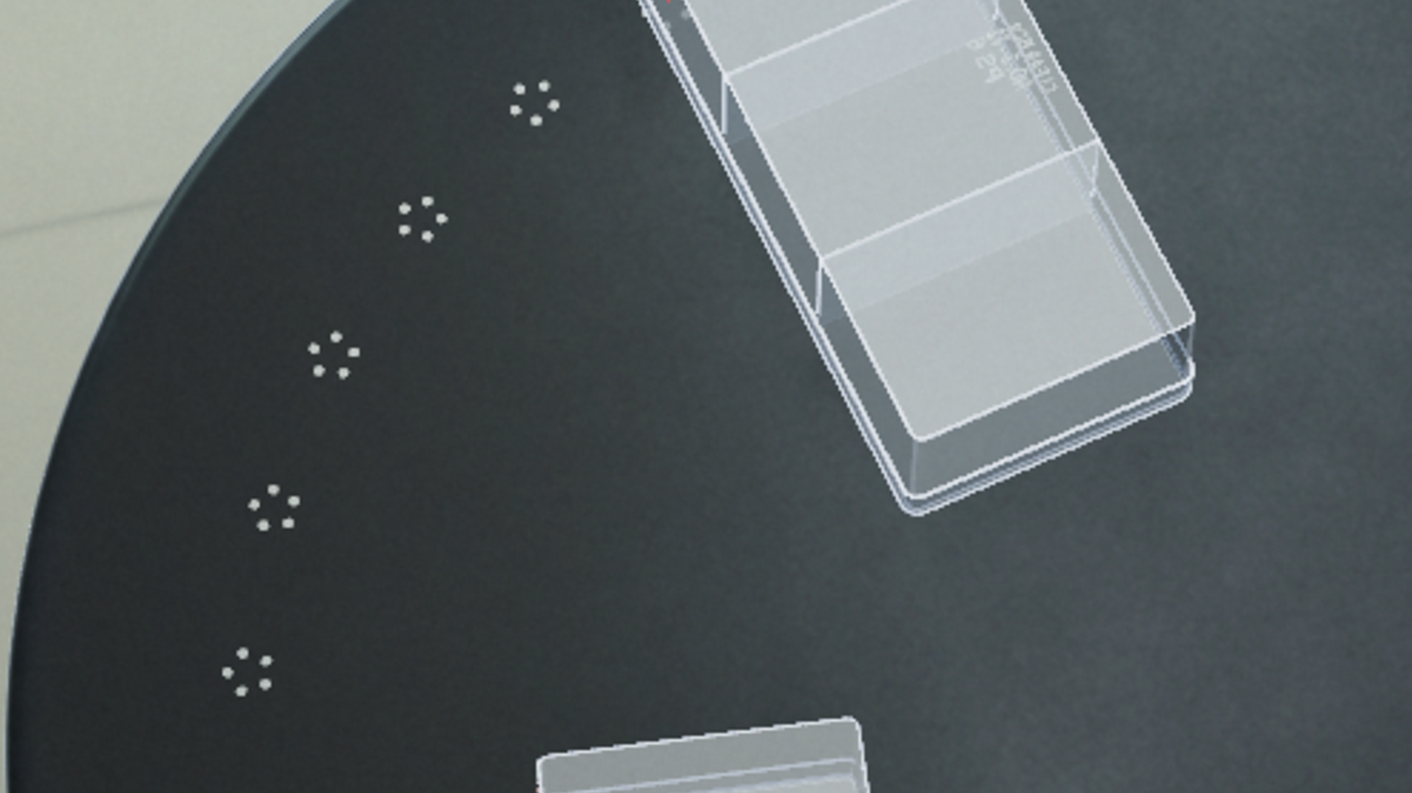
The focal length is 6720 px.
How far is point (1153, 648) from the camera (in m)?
2.063
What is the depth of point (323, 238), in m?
2.119
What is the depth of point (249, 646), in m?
2.056
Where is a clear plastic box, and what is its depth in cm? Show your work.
Position in the image: (1068, 312)
Edge pixels: (765, 215), (1057, 63)
Span in the image = √((1057 - 765)² + (215 - 63)²) = 329 px
Real span ≈ 10.3 cm
Depth = focal length × real span / span in the image = 6720 × 10.3 / 329 = 210.4 cm
